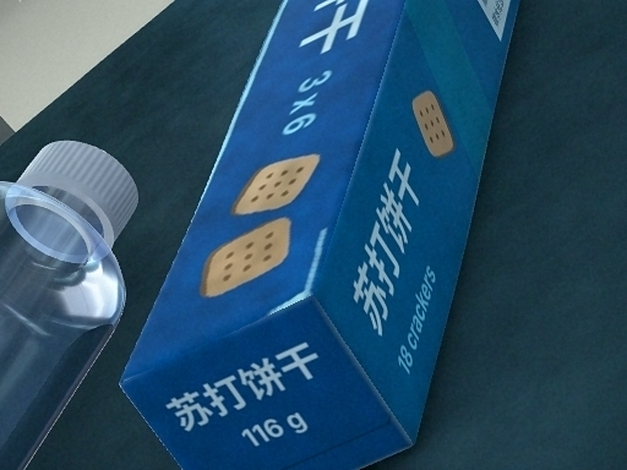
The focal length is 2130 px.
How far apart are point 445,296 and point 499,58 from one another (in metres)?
0.097

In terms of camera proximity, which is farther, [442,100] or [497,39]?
[497,39]

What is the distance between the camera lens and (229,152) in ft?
1.586

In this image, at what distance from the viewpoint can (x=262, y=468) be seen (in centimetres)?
42.9

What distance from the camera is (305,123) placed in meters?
0.466

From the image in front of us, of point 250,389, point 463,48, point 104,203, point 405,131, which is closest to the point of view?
point 250,389

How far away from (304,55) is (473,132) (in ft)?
0.143

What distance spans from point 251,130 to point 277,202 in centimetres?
4.5

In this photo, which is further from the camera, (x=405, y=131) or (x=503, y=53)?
(x=503, y=53)

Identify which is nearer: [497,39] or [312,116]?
[312,116]

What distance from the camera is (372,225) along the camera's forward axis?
431mm

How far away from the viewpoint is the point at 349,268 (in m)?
0.417

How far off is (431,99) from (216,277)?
0.074m

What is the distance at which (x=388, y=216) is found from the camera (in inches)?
17.27

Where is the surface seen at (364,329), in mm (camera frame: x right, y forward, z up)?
(10, 414, -18)

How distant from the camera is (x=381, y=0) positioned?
0.493m

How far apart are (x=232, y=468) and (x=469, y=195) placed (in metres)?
0.090

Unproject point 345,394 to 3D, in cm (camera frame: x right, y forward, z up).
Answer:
(0.6, 41.3, -3.1)

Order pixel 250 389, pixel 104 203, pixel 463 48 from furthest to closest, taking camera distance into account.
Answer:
pixel 104 203
pixel 463 48
pixel 250 389

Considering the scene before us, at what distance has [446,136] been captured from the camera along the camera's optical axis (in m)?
0.478

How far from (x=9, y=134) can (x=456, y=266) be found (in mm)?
664

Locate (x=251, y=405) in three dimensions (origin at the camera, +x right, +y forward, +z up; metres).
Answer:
(-0.012, 0.420, -0.034)

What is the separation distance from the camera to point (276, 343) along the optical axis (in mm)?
410
